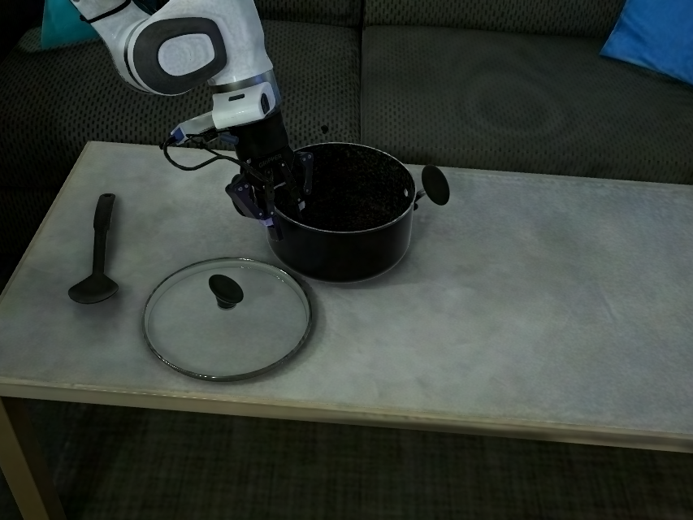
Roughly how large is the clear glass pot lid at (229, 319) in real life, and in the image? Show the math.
Real span ≈ 23.3 cm
Edge pixels: (141, 319), (311, 319)
Span in pixels = 311 - 141 = 170 px
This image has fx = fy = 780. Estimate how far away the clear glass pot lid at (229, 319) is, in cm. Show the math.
Depth = focal length · real span / span in pixels = 780 · 23.3 / 170 = 106.9 cm
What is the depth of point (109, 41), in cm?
102.7
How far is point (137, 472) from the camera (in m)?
1.417
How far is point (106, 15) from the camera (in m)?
1.009
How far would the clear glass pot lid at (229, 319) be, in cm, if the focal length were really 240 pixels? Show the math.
Depth = focal length · real span / span in pixels = 240 · 23.3 / 170 = 32.9 cm
